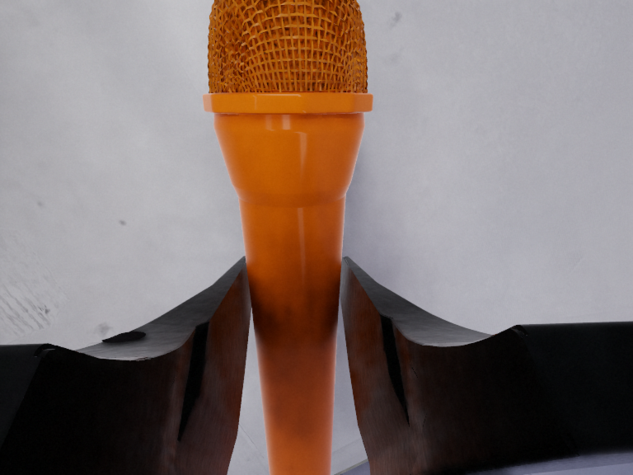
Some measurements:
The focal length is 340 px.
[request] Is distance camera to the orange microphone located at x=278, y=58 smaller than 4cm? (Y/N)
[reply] N
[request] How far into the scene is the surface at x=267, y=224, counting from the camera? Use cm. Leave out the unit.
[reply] 10.4
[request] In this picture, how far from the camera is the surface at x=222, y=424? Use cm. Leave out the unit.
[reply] 9.4
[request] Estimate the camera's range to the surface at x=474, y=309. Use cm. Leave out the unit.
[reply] 24.2
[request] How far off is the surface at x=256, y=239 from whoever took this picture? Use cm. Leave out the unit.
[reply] 10.9
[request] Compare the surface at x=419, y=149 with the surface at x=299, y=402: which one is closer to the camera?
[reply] surface at x=299, y=402
